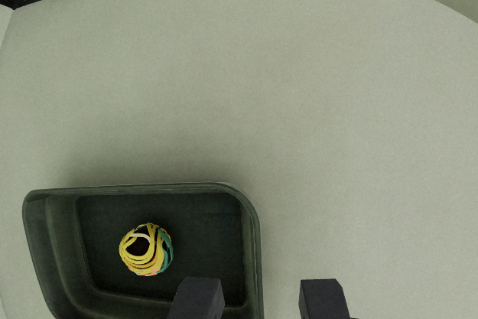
The arm's lateral step to align the jaws with the surface at <109, 212> is 11.7 cm left.
Looking through the wrist camera, the vertical separation between the gripper's forward line and the surface at <9, 131> is 7.1 cm up.
In the gripper's forward direction, the gap from the tips to the surface at <424, 246> measures 5.5 cm.
The gripper's remaining advance to be level with the surface at <109, 212> is 6.8 cm.
In the left-right direction, the surface at <9, 131> is displaced from the claw by 26.0 cm left.
The lateral offset of the surface at <424, 246> from the gripper fingertips is 11.3 cm right.
The photo places the surface at <9, 131> at a depth of 16.4 cm.
